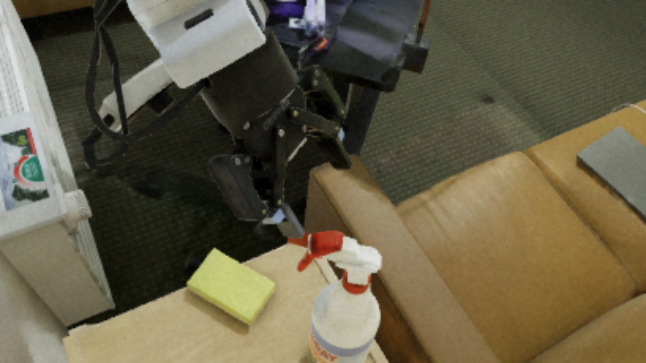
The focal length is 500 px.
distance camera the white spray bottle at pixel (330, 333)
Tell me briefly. The depth of the white spray bottle at pixel (330, 333) is 23 in.
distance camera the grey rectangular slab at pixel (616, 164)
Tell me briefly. The depth of the grey rectangular slab at pixel (616, 164) is 54 in.
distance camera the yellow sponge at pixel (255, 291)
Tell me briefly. The depth of the yellow sponge at pixel (255, 291) is 30 in.
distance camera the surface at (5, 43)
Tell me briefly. The depth of the surface at (5, 43) is 49 in.
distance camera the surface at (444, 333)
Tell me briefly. The depth of the surface at (444, 333) is 32 in.
